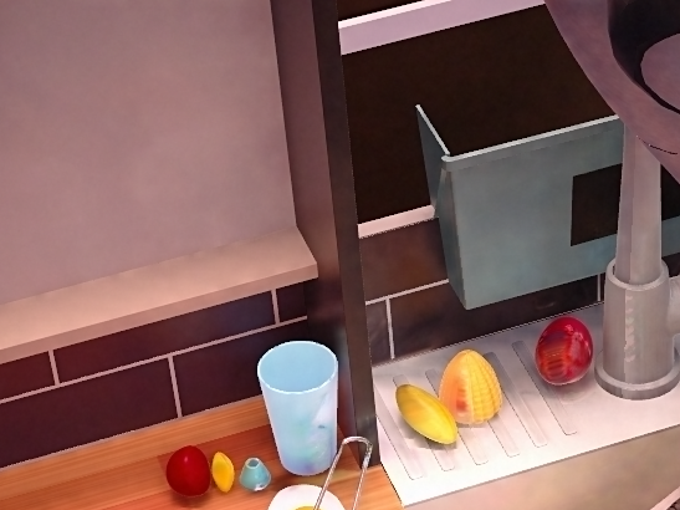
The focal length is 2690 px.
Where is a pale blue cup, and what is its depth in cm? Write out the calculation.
Location: (287, 373)
Edges: (297, 340), (297, 473)
Apparent size = 473 - 340 = 133 px
Actual size ≈ 7.5 cm
Depth = focal length * actual size / apparent size = 2690 * 7.5 / 133 = 151.7 cm
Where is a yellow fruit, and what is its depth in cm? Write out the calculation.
Location: (433, 419)
Edges: (399, 386), (453, 441)
Apparent size = sqrt((453 - 399)^2 + (441 - 386)^2) = 77 px
Actual size ≈ 4.6 cm
Depth = focal length * actual size / apparent size = 2690 * 4.6 / 77 = 160.7 cm
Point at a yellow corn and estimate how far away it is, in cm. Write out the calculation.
Location: (461, 398)
Edges: (450, 363), (491, 417)
Apparent size = sqrt((491 - 450)^2 + (417 - 363)^2) = 68 px
Actual size ≈ 3.9 cm
Depth = focal length * actual size / apparent size = 2690 * 3.9 / 68 = 154.3 cm
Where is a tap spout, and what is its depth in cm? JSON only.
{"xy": [634, 209], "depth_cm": 146.0}
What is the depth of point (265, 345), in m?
1.528
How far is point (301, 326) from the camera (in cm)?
152.8
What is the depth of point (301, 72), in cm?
135.9
